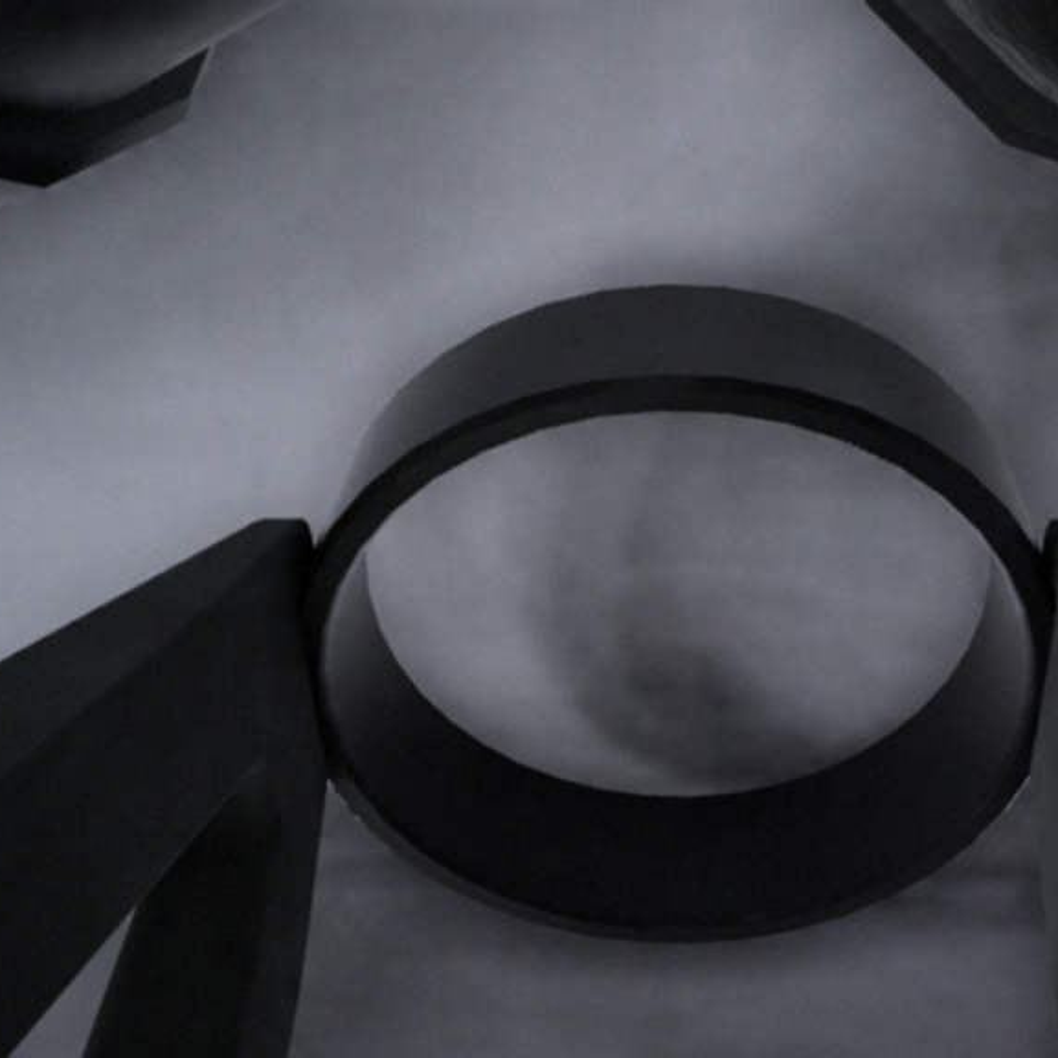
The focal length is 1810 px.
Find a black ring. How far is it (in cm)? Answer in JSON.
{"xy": [664, 869], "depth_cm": 11.8}
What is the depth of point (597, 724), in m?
0.12
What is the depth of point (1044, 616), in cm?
9.9
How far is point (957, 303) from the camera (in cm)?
11.0
